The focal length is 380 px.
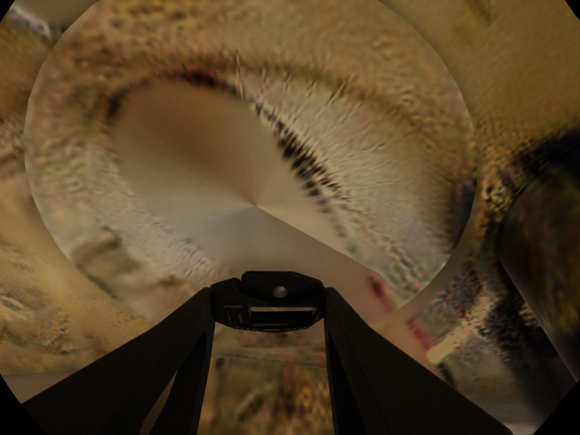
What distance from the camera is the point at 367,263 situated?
0.497 feet

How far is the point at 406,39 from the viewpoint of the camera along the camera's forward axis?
9.5 centimetres

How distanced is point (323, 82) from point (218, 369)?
0.147 metres

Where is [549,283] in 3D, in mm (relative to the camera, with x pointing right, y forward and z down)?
(78, 116, 20)

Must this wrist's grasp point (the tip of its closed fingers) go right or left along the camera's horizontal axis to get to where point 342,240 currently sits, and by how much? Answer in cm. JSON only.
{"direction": "right", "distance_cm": 2.7}

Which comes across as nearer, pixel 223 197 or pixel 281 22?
pixel 281 22

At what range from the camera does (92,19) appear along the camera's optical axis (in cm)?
9.3

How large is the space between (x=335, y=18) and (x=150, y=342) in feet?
0.293

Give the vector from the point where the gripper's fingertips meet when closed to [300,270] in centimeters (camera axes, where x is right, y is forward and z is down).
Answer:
(1.1, 2.1, -0.8)

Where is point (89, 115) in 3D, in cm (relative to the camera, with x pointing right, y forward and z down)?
(-6.0, 11.5, -3.1)

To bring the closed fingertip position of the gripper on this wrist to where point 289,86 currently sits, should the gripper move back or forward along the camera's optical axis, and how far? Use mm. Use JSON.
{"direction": "back", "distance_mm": 23}

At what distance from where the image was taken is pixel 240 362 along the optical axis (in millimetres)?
194

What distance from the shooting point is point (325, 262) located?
15.1 cm

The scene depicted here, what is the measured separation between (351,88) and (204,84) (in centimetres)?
4.2

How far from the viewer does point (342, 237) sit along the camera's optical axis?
143 mm

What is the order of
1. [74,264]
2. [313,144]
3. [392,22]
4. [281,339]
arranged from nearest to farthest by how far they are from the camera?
1. [392,22]
2. [313,144]
3. [74,264]
4. [281,339]

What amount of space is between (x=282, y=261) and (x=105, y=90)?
0.084 m

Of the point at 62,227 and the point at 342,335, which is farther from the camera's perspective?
the point at 62,227

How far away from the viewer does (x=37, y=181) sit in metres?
0.120

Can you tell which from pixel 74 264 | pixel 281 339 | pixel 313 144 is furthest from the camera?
pixel 281 339

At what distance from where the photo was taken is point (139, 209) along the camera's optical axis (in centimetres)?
13.6

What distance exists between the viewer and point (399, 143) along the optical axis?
12.1 cm

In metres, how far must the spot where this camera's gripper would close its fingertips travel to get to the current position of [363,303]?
0.047

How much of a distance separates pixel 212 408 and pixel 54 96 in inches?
5.59

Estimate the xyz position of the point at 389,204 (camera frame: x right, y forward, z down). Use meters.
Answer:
(0.035, 0.134, -0.005)

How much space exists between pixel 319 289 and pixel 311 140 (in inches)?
1.90

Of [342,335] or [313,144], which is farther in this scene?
[313,144]
